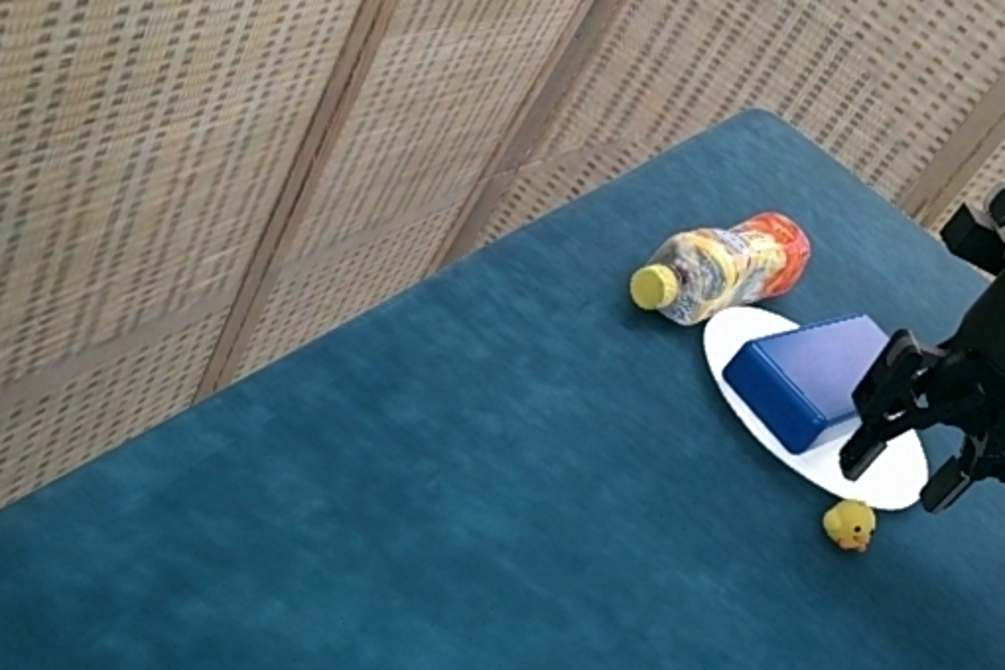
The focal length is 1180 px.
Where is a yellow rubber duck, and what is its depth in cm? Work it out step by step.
Position in the image: (840, 525)
Edge pixels: (824, 517), (874, 528)
Size in pixels = sqrt((874 - 824)^2 + (528 - 517)^2) = 51 px
Physical size: about 3.4 cm
Depth = focal length * physical size / size in pixels = 1180 * 3.4 / 51 = 78.7 cm
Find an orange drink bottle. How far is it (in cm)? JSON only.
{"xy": [739, 270], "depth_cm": 88.8}
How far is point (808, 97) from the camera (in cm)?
150.5
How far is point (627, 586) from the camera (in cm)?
65.6
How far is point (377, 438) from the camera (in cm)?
63.3
